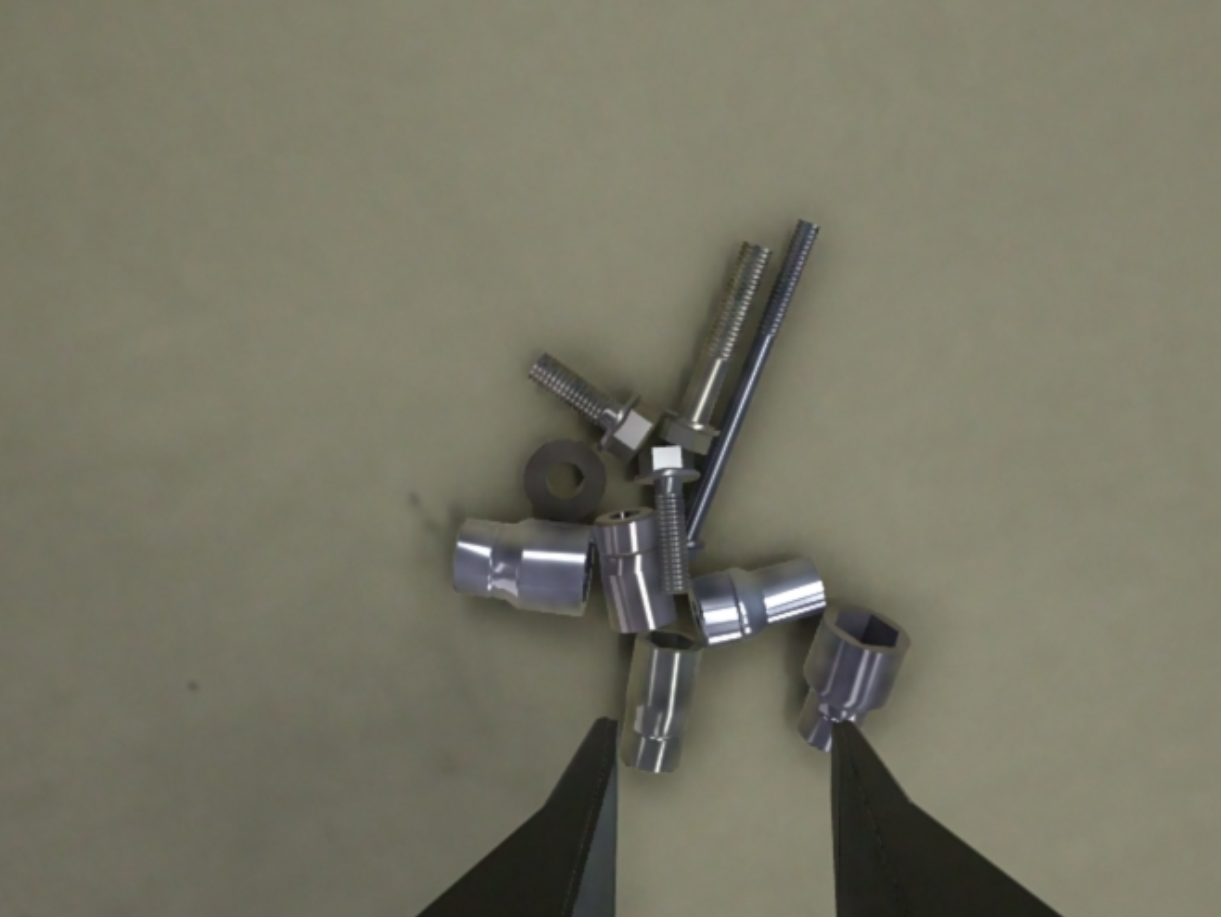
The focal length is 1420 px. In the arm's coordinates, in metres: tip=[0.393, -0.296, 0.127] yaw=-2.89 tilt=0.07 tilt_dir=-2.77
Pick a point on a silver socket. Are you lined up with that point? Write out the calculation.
Silver socket: at (672, 700)
Going straight down, the gripper lands at: (685, 625)
Error right in the image: about -0.004 m
Error up in the image: about -0.010 m
Image right, in the arm's axes = (cos(yaw), sin(yaw)) = (cos(-2.89), sin(-2.89)) = (-0.969, -0.249)
Image up, in the arm's axes = (-sin(yaw), cos(yaw)) = (0.249, -0.969)
Move = error right * image right + error up * image up = -0.004 * (-0.969, -0.249) + (-0.010) * (0.249, -0.969) = (0.001, 0.011) m
Target = tip + move = (0.393, -0.296) + (0.001, 0.011) = (0.394, -0.285) m
Length of the move = sqrt(0.001^2 + 0.011^2) = 0.011 m
Lined up (within 0.02 m)? 0.011 < 0.02, so yes
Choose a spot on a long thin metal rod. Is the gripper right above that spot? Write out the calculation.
Long thin metal rod: at (791, 277)
Going straight down, the gripper lands at: (685, 625)
Error right in the image: about 0.019 m
Error up in the image: about 0.067 m
Image right, in the arm's axes = (cos(yaw), sin(yaw)) = (cos(-2.89), sin(-2.89)) = (-0.969, -0.249)
Image up, in the arm's axes = (-sin(yaw), cos(yaw)) = (0.249, -0.969)
Move = error right * image right + error up * image up = 0.019 * (-0.969, -0.249) + 0.067 * (0.249, -0.969) = (-0.002, -0.070) m
Target = tip + move = (0.393, -0.296) + (-0.002, -0.070) = (0.391, -0.366) m
Length of the move = sqrt((-0.002)^2 + (-0.070)^2) = 0.070 m
Lined up (within 0.02 m)? 0.070 >= 0.02, so no
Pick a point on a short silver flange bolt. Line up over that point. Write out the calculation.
Short silver flange bolt: at (635, 416)
Going straight down, the gripper lands at: (685, 625)
Error right in the image: about -0.010 m
Error up in the image: about 0.043 m
Image right, in the arm's axes = (cos(yaw), sin(yaw)) = (cos(-2.89), sin(-2.89)) = (-0.969, -0.249)
Image up, in the arm's axes = (-sin(yaw), cos(yaw)) = (0.249, -0.969)
Move = error right * image right + error up * image up = -0.010 * (-0.969, -0.249) + 0.043 * (0.249, -0.969) = (0.020, -0.039) m
Target = tip + move = (0.393, -0.296) + (0.020, -0.039) = (0.413, -0.335) m
Length of the move = sqrt(0.020^2 + (-0.039)^2) = 0.044 m
Lined up already (within 0.02 m)? 0.044 >= 0.02, so no
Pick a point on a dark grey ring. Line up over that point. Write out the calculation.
Dark grey ring: at (546, 503)
Going straight down, the gripper lands at: (685, 625)
Error right in the image: about -0.026 m
Error up in the image: about 0.026 m
Image right, in the arm's axes = (cos(yaw), sin(yaw)) = (cos(-2.89), sin(-2.89)) = (-0.969, -0.249)
Image up, in the arm's axes = (-sin(yaw), cos(yaw)) = (0.249, -0.969)
Move = error right * image right + error up * image up = -0.026 * (-0.969, -0.249) + 0.026 * (0.249, -0.969) = (0.032, -0.019) m
Target = tip + move = (0.393, -0.296) + (0.032, -0.019) = (0.425, -0.315) m
Length of the move = sqrt(0.032^2 + (-0.019)^2) = 0.037 m
Lined up already (within 0.02 m)? 0.037 >= 0.02, so no
